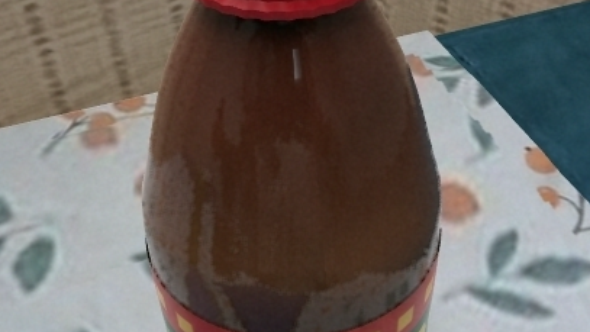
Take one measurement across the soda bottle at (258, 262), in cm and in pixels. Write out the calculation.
Real size ≈ 5.8 cm
Endpoints: (149, 262), (437, 262)
Size in pixels = 437 - 149 = 288 px
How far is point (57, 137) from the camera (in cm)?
45.0
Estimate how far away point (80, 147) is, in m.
0.45
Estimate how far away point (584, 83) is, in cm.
48.8
